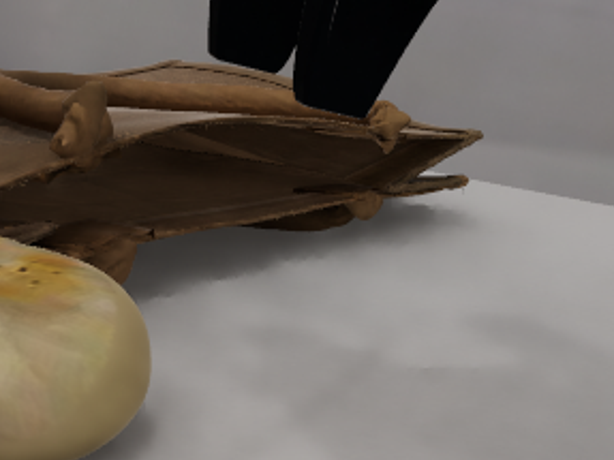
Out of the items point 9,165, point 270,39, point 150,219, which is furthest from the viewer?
point 150,219

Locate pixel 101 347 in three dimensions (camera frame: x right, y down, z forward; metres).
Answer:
(-0.047, 0.027, 0.219)

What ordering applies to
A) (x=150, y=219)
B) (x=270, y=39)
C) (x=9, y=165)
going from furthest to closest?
(x=150, y=219)
(x=9, y=165)
(x=270, y=39)

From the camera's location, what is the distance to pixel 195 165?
1.861 ft

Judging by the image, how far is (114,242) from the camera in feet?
1.097

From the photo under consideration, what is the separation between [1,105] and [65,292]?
0.577 feet

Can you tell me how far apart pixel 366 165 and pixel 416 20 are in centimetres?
26.5

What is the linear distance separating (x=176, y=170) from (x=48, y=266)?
0.303 metres

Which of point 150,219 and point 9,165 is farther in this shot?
point 150,219

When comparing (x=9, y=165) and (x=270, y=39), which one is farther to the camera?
(x=9, y=165)

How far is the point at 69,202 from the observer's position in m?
0.420

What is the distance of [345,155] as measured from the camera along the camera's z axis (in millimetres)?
510

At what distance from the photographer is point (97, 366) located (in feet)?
0.710

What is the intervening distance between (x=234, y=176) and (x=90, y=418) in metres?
0.319

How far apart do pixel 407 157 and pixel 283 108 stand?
0.252 feet

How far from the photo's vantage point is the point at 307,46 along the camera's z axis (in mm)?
222

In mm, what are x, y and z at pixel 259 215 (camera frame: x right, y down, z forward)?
(-20, -6, 399)

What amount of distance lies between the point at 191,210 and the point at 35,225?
0.342ft

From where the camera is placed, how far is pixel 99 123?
0.323 meters

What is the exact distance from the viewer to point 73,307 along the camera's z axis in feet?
0.731

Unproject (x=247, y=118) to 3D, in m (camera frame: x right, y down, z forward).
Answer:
(-0.024, -0.044, 0.381)

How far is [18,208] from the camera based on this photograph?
0.404 metres
